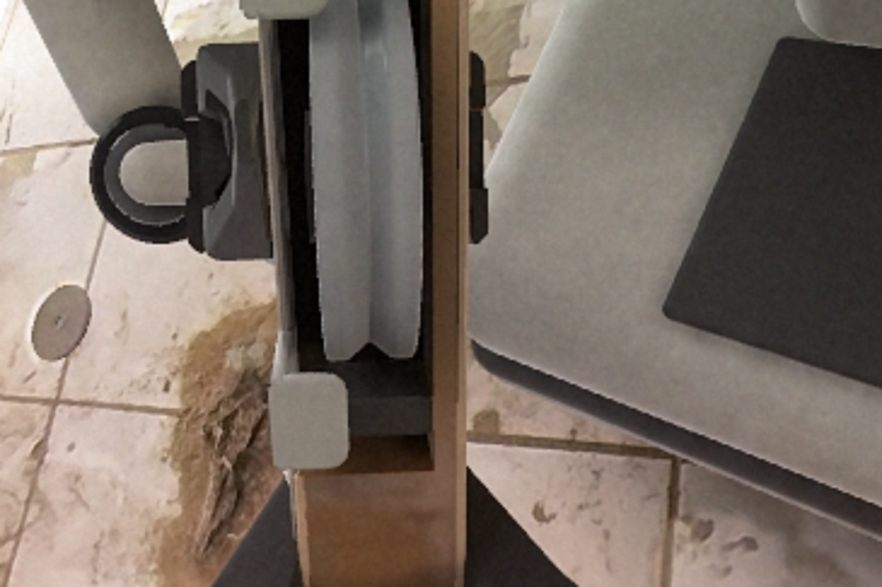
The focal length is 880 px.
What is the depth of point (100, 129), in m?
0.418
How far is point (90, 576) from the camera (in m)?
0.787
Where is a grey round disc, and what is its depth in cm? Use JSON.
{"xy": [64, 305], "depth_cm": 93.3}
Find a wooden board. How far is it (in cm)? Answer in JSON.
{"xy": [358, 107], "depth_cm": 6.1}
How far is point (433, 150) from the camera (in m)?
0.069
